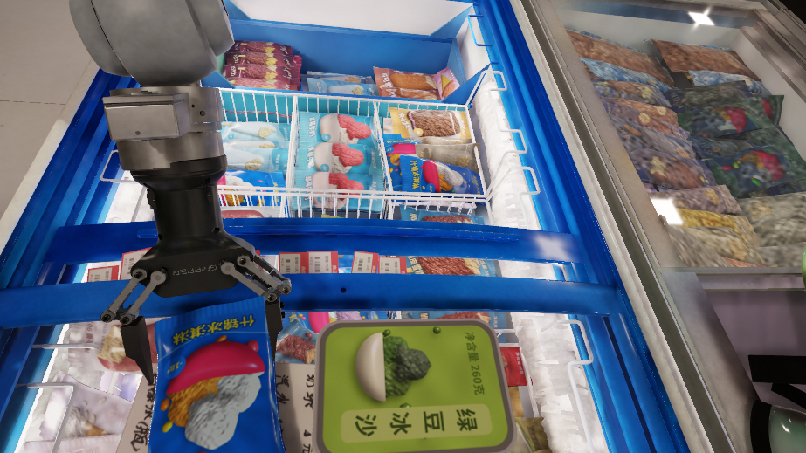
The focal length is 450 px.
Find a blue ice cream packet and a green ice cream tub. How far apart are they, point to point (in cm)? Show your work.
Blue ice cream packet: pixel (232, 436), depth: about 39.2 cm
Green ice cream tub: pixel (394, 373), depth: about 42.4 cm
Offset across the image: about 14.5 cm
Depth offset = 42.4 - 39.2 = 3.2 cm
Total distance = sqrt(offset across the image^2 + depth offset^2) = sqrt(14.5^2 + 3.2^2) = 14.8 cm
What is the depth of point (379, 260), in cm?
56.9
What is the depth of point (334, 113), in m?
1.015
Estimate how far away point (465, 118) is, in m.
1.048
